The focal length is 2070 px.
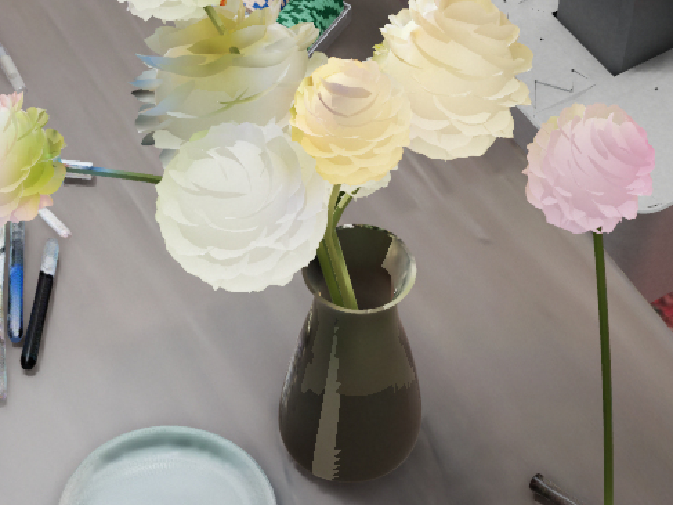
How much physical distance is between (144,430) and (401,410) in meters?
0.191

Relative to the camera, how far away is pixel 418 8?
1332mm

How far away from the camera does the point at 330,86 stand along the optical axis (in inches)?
50.12

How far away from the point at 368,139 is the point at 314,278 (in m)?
0.148

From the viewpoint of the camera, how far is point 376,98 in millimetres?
1278

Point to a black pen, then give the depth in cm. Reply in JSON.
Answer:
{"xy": [46, 260], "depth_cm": 159.9}

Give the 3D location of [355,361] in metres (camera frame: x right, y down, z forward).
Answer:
(0.013, 0.074, 1.405)

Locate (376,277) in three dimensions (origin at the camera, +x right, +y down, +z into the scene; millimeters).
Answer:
(28, 17, 1424)

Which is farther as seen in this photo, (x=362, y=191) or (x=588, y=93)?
(x=588, y=93)

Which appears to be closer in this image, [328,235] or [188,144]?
[188,144]

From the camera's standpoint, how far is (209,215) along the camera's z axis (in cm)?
123.9

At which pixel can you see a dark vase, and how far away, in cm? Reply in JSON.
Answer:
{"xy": [359, 383], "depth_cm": 141.6}

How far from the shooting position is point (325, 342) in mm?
1405

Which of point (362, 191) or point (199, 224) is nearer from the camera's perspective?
point (199, 224)

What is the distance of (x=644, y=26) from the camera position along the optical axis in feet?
7.846

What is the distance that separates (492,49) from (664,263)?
1.139 m

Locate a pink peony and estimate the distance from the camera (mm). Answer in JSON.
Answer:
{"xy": [601, 175], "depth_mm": 1278}

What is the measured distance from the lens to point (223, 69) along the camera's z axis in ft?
4.349

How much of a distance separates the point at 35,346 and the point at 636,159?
50.7 cm

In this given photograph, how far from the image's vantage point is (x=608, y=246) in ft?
7.743
